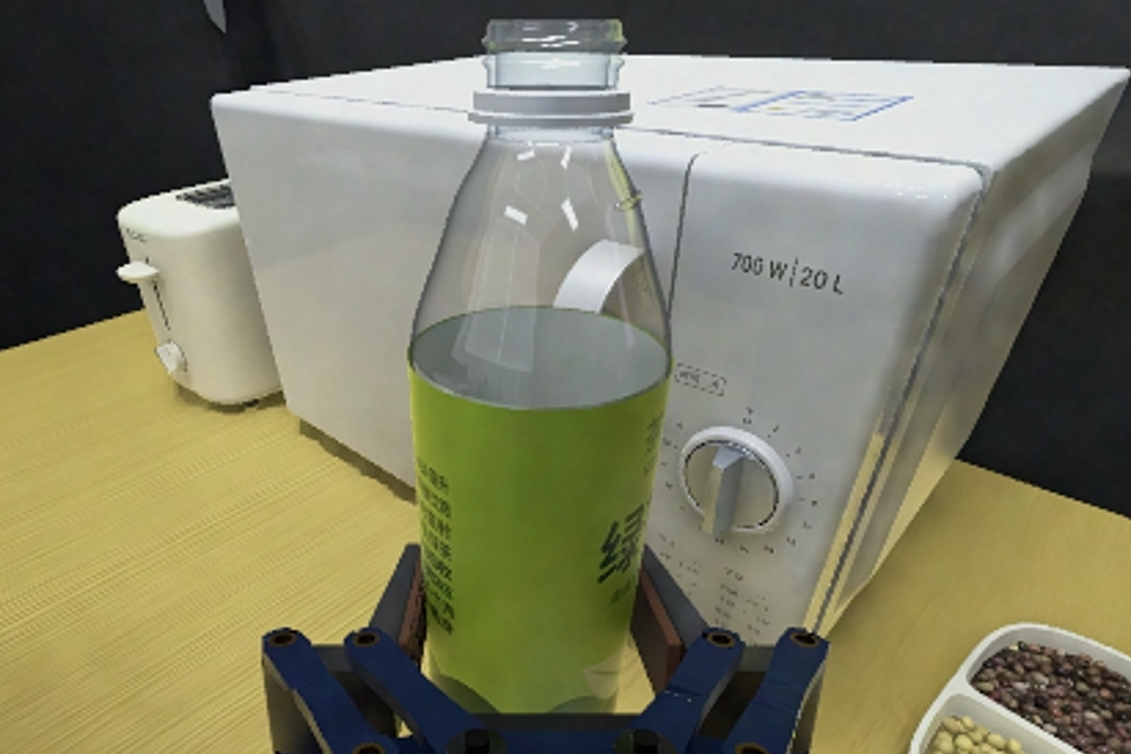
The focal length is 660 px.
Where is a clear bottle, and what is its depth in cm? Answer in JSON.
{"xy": [543, 419], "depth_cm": 13.2}
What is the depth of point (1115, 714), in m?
0.31
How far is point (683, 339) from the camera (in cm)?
25.2
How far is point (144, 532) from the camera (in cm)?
46.2
